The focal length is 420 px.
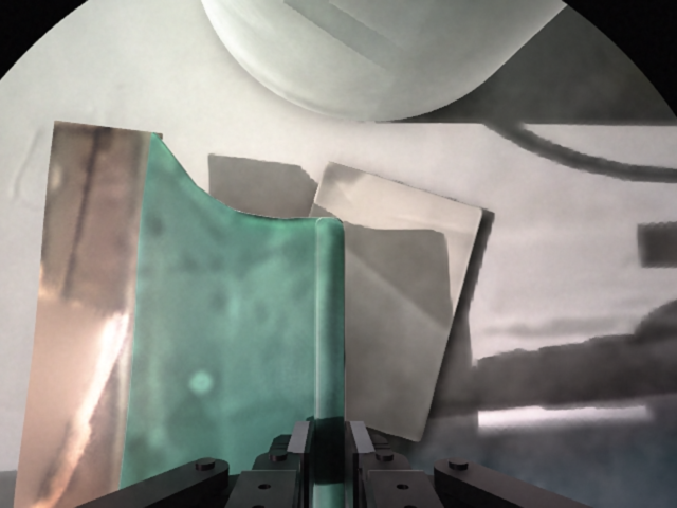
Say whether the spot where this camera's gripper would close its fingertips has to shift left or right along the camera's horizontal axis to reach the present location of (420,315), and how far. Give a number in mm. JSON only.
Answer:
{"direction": "right", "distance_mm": 46}

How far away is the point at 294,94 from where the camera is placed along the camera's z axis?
0.741 ft

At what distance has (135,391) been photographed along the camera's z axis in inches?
6.17

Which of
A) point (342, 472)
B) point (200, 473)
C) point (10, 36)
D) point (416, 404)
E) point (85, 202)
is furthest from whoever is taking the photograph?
point (416, 404)

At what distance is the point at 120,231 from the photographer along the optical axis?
0.17 m

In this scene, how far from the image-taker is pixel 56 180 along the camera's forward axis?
17.3 centimetres

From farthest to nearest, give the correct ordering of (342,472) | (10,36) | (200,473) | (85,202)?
(85,202), (342,472), (200,473), (10,36)

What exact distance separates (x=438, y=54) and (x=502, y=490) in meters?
0.15

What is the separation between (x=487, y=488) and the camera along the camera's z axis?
95mm

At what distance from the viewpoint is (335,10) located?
14.3 cm

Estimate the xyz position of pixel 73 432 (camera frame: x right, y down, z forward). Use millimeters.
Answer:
(-101, 68, 157)

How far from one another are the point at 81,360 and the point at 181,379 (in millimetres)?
41

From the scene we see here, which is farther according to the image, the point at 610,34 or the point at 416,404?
the point at 416,404

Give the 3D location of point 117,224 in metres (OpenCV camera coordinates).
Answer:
(-0.092, -0.012, 0.171)

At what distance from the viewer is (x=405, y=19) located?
143 millimetres

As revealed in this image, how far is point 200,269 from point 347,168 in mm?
100

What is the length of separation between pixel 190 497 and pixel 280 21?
16.3 cm

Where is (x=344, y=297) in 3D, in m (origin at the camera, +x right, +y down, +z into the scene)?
(0.002, 0.017, 0.162)

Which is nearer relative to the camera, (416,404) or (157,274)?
(157,274)

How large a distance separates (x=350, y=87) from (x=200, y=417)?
0.517ft

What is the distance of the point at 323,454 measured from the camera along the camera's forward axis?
151 mm

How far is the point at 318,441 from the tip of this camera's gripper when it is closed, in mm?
7

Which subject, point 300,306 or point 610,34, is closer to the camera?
point 610,34

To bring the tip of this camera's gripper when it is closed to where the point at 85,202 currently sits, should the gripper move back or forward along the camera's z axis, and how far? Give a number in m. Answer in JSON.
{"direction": "forward", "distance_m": 0.024}

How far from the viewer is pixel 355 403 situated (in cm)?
21.4

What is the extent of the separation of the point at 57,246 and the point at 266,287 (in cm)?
8.8

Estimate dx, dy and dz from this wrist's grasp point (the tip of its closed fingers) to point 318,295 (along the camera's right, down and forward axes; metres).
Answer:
(-0.004, -0.055, 0.014)
